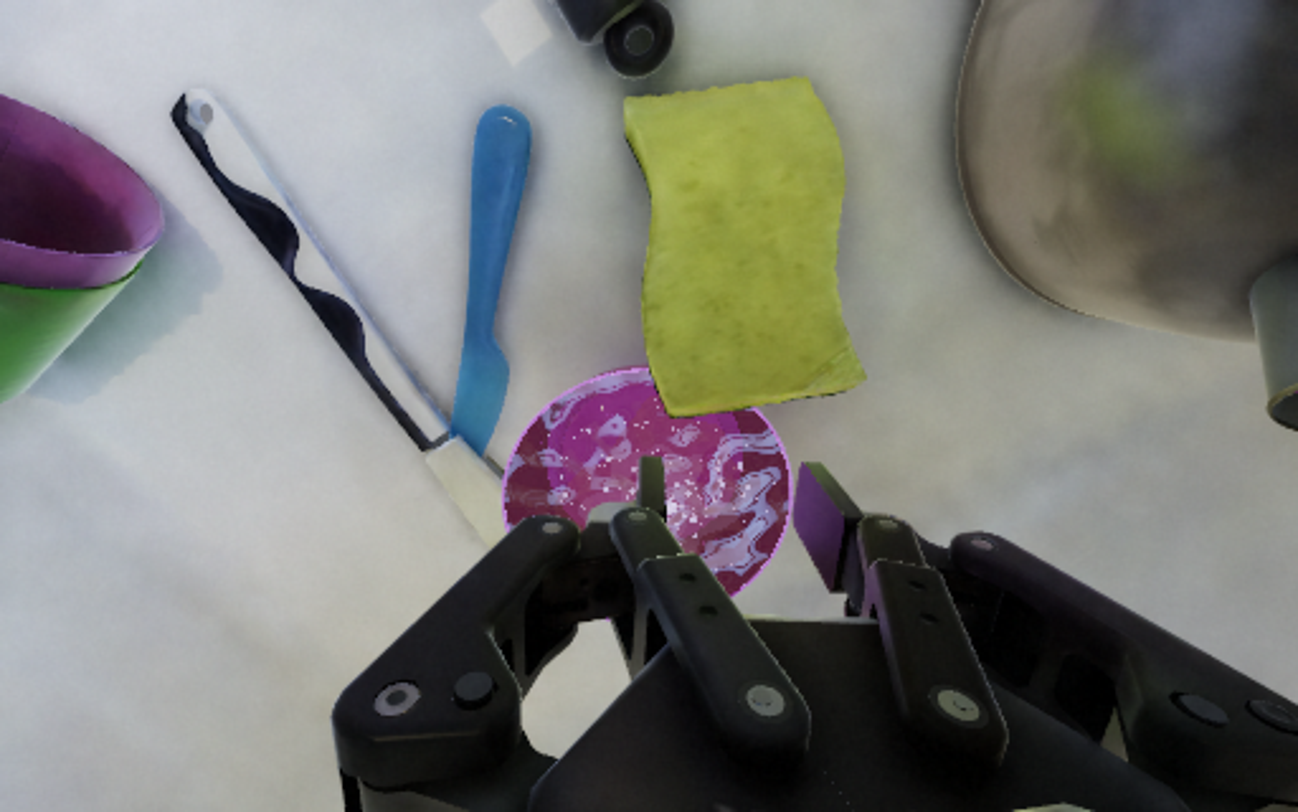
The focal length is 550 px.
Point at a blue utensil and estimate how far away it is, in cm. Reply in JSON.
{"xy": [510, 130], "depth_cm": 21.4}
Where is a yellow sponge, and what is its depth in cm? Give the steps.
Position in the image: (746, 249)
Opposite edges: (726, 86), (759, 405)
Size in the image = sqrt((759 - 726)**2 + (405 - 86)**2) = 321 px
Physical size ~ 11.6 cm
Distance = focal length * physical size / size in the image = 550 * 11.6 / 321 = 19.9 cm
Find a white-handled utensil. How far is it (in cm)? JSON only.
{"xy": [275, 229], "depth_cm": 22.3}
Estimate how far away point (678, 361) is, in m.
0.188
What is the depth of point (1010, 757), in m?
0.072
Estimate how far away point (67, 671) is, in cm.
22.6
